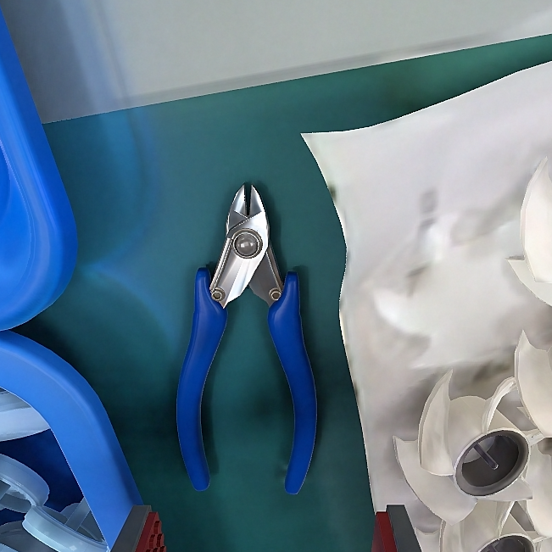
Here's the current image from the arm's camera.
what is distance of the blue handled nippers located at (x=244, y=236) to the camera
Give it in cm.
The distance from the camera to the blue handled nippers located at (x=244, y=236) is 12.4 cm.
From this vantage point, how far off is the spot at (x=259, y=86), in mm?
The spot at (x=259, y=86) lies at roughly 117 mm from the camera.
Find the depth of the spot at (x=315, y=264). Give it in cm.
The estimated depth of the spot at (x=315, y=264) from the camera is 13.6 cm.
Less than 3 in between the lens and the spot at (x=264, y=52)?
No.
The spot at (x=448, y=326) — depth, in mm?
From the lens, the spot at (x=448, y=326) is about 114 mm away.
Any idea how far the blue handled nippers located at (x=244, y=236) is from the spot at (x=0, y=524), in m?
The blue handled nippers located at (x=244, y=236) and the spot at (x=0, y=524) sit about 0.175 m from each other.
